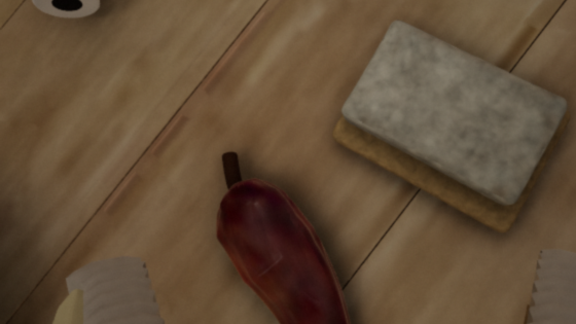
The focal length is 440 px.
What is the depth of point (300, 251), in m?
0.236
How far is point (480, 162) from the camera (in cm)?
23.3
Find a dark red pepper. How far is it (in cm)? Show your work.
Location: (271, 259)
Opposite edges: (257, 296), (326, 251)
Apparent size = √((326 − 257)² + (296 − 251)²) = 82 px
Actual size ≈ 4.5 cm
Distance from the camera = focal length × actual size / apparent size = 440 × 4.5 / 82 = 24.1 cm
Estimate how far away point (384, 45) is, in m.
0.250
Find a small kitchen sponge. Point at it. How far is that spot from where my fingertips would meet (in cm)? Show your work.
Where the fingertips would meet: pixel (339, 291), depth ≈ 11.9 cm
Small kitchen sponge: pixel (490, 159), depth ≈ 23.2 cm
Ahead = object depth − fingertip depth = 23.2 − 11.9 = 11.3 cm
Right of the fingertips ≈ 8.2 cm
Down from the fingertips ≈ -3.4 cm
Distance = √(ahead² + right² + down²) = √(11.3² + 8.2² + (-3.4)²) = 14.4 cm
